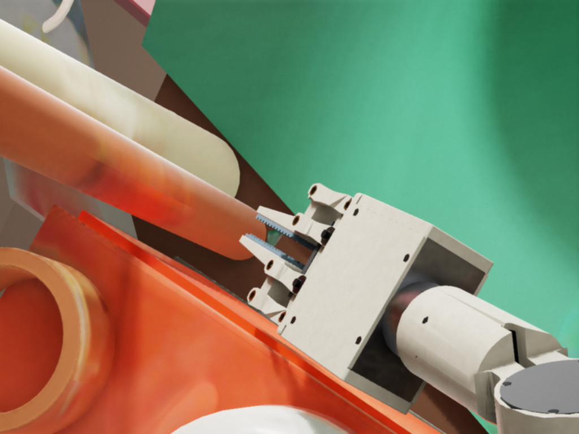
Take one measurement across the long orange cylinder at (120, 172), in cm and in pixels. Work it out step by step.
Actual size ≈ 3.7 cm
Opposite edges: (104, 202), (138, 143)
Apparent size = √((138 - 104)² + (202 - 143)²) = 68 px
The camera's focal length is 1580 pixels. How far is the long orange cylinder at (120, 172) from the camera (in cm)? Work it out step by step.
Distance from the camera = focal length × actual size / apparent size = 1580 × 3.7 / 68 = 86.0 cm
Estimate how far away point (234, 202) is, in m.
1.027
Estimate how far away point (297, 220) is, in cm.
83.7
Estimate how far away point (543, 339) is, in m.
0.635
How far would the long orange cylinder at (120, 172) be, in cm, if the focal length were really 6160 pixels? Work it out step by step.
Distance from the camera = focal length × actual size / apparent size = 6160 × 3.7 / 68 = 335.2 cm
